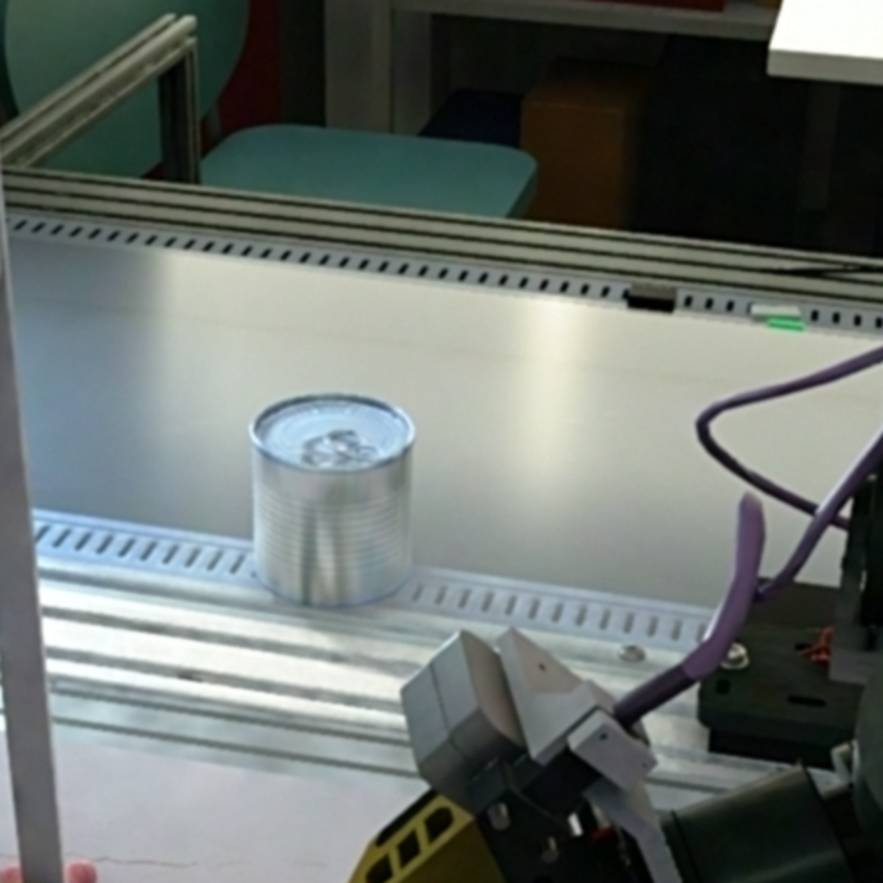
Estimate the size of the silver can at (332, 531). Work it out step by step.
Actual size ≈ 10.5 cm
Opposite edges: (332, 392), (332, 608)
Size in the image = 608 - 392 = 216 px
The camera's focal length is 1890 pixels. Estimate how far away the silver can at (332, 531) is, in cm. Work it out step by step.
Depth = focal length · actual size / size in the image = 1890 · 10.5 / 216 = 91.9 cm
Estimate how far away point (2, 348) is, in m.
0.386
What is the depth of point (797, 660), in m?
0.809
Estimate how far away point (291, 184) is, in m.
2.368
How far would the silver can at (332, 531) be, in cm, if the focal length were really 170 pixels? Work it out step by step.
Depth = focal length · actual size / size in the image = 170 · 10.5 / 216 = 8.3 cm
